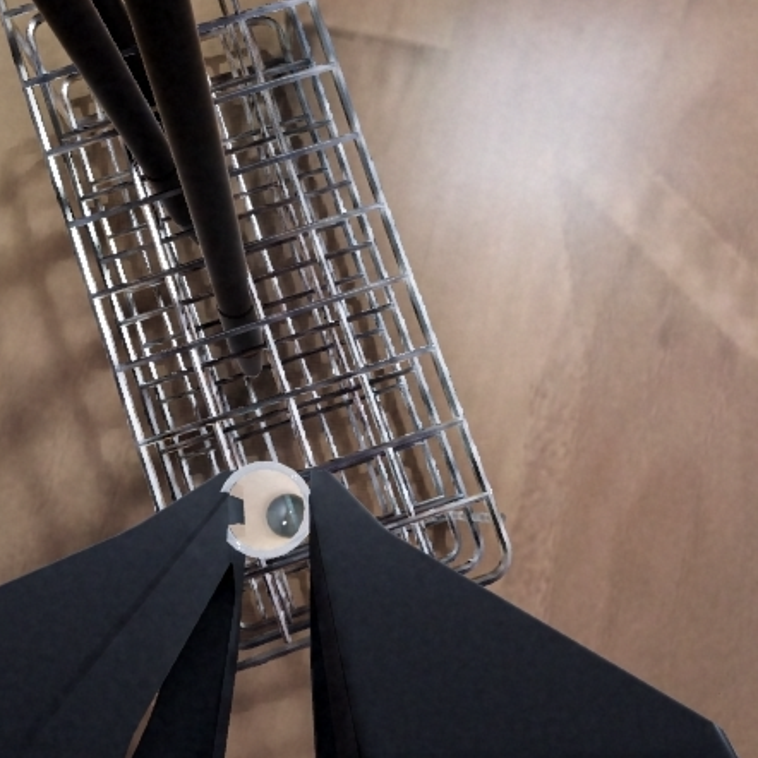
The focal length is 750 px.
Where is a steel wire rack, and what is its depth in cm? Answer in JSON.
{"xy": [417, 518], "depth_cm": 14.4}
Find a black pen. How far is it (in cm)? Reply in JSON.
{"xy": [150, 6], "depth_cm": 8.6}
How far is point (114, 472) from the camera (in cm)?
19.9
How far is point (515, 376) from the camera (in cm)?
20.4
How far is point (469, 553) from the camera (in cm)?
19.8
